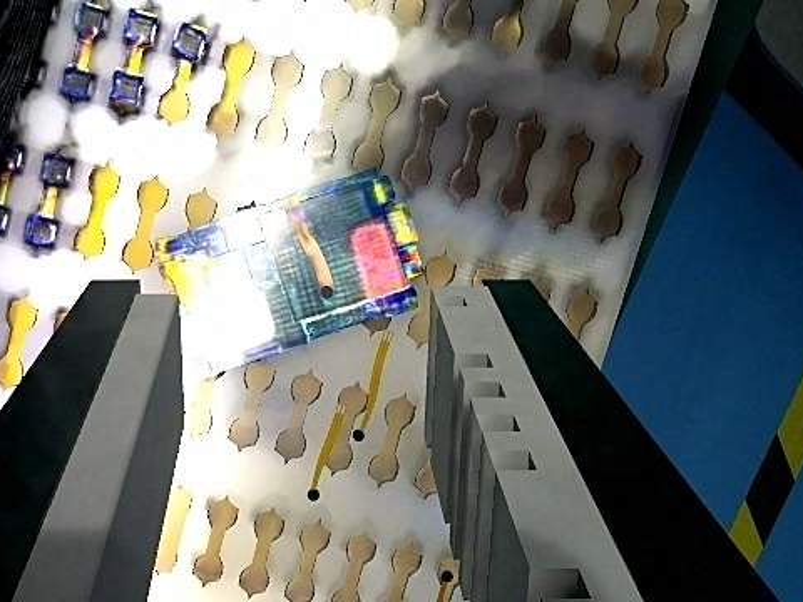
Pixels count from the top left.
wrist camera vertical offset from the gripper's centerline to the yellow strip at column 340, row 413
No need to be exact. -> down: 0.12m
Figure out whether the rectangular multicoloured slab at column 230, row 280 lies left or right of the hand. -> left
What's the lateral misalignment of point column 736, row 42 relative to the jaws? No need to be exact. -> right: 0.13m
am i left of the yellow strip at column 340, row 413
Write 1 for yes and 0 for no. -> 1
does the gripper need to shift right to line up with point column 644, row 112
Write 1 for yes and 0 for no. -> 1
Is the gripper pointing at point column 355, row 216 tightly enough, meaning within 0.03m? Write 1 for yes and 0 for no. -> 0
